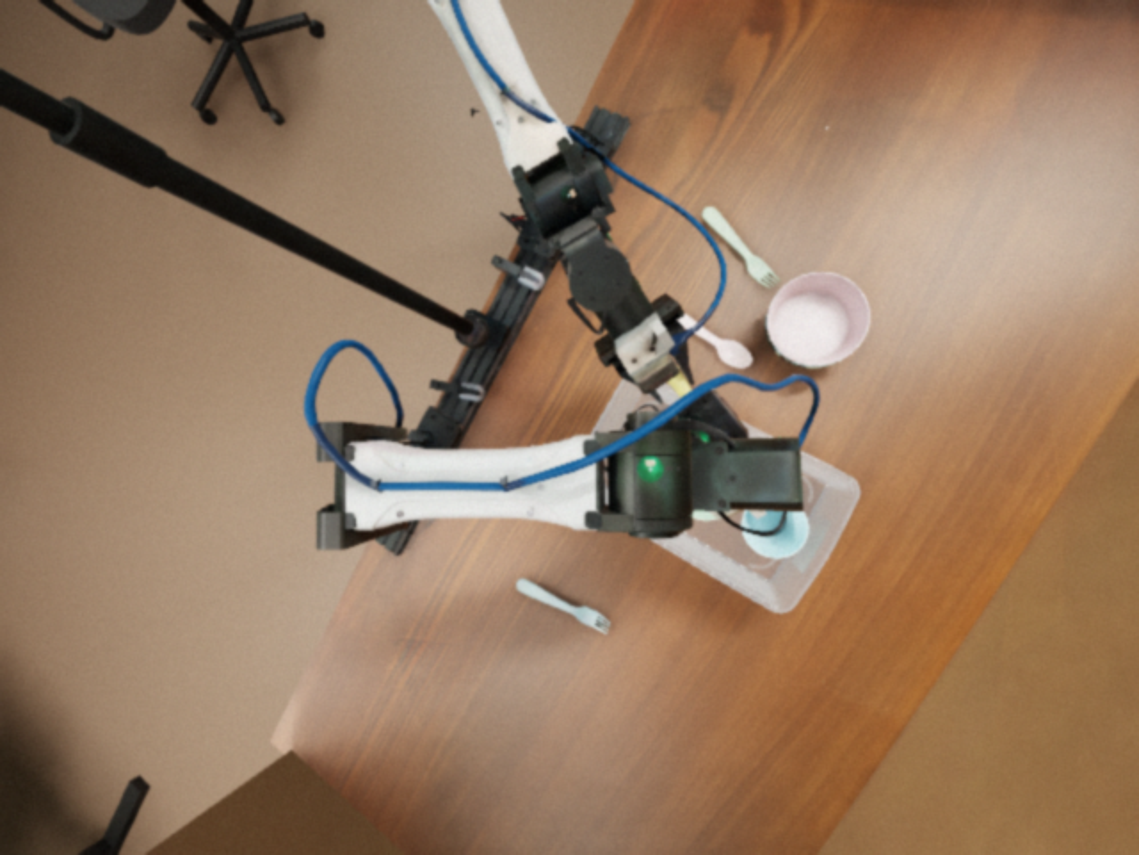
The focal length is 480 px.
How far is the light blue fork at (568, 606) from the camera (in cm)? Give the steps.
Actual size ≈ 15.4 cm
Edges: (518, 581), (608, 626)
Size in pixels = √((608 - 518)² + (626 - 581)²) = 101 px
Distance = focal length · actual size / size in pixels = 480 · 15.4 / 101 = 73.2 cm
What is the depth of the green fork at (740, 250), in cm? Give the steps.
Actual size ≈ 15.5 cm
Edges: (703, 210), (773, 286)
Size in pixels = √((773 - 703)² + (286 - 210)²) = 103 px
Distance = focal length · actual size / size in pixels = 480 · 15.5 / 103 = 72.2 cm
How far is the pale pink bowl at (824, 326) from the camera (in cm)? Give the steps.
Actual size ≈ 11.8 cm
Edges: (818, 272), (818, 365)
Size in pixels = 365 - 272 = 93 px
Distance = focal length · actual size / size in pixels = 480 · 11.8 / 93 = 60.9 cm
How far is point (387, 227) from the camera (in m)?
1.755
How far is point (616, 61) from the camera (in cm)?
77.1
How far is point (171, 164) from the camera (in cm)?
35.5
